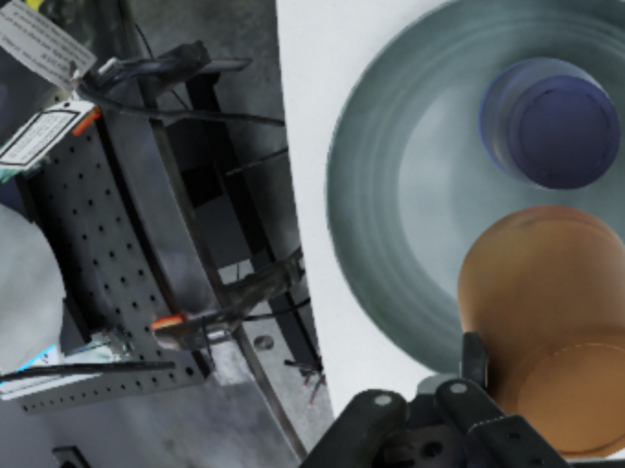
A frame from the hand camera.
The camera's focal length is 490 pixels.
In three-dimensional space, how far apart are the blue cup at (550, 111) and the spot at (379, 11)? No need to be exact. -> 14 centimetres
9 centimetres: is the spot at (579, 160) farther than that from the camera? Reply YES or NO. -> YES
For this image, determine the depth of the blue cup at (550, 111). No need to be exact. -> 19 centimetres
